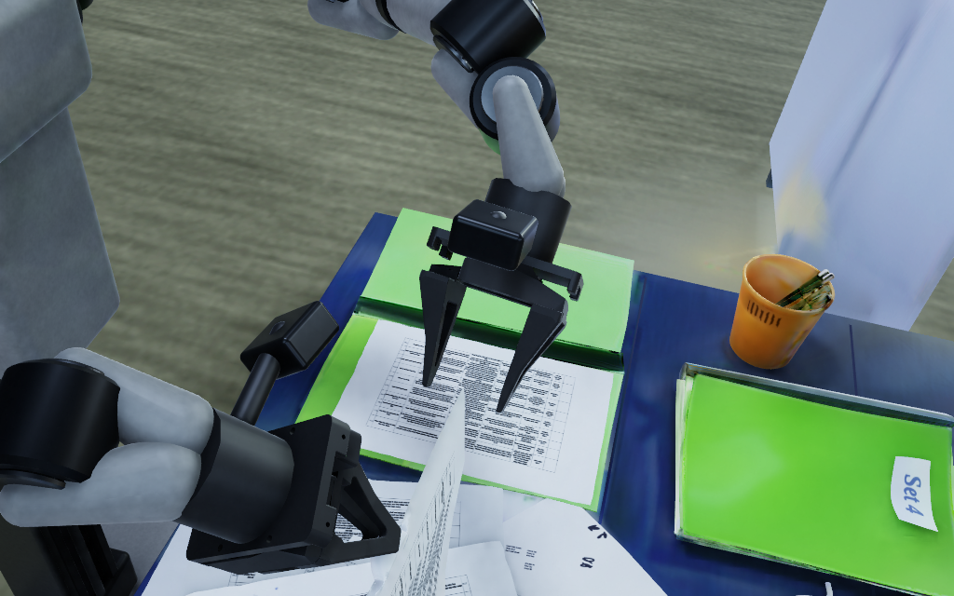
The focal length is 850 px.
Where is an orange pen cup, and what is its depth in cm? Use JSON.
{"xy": [784, 332], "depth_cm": 110.3}
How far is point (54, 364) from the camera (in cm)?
38.5
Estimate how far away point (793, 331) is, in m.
1.099
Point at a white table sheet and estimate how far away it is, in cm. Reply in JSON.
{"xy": [411, 568], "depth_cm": 56.9}
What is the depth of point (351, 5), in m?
0.777
